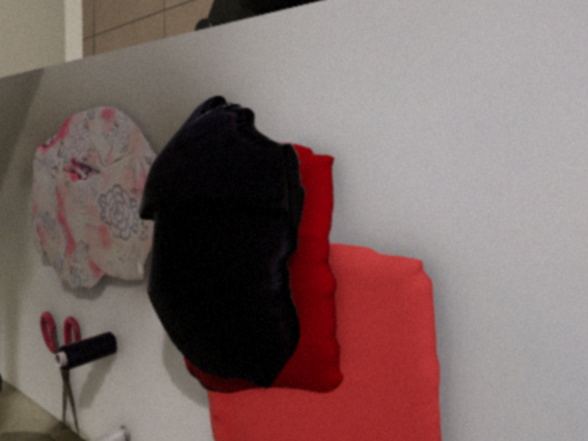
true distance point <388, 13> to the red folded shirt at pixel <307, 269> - 0.16 m
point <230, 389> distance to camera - 0.33 m
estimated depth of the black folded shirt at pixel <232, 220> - 0.28 m
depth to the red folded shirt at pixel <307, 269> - 0.28 m
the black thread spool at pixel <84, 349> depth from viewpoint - 0.44 m
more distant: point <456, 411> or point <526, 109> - Point <456, 411>
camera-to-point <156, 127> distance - 0.41 m
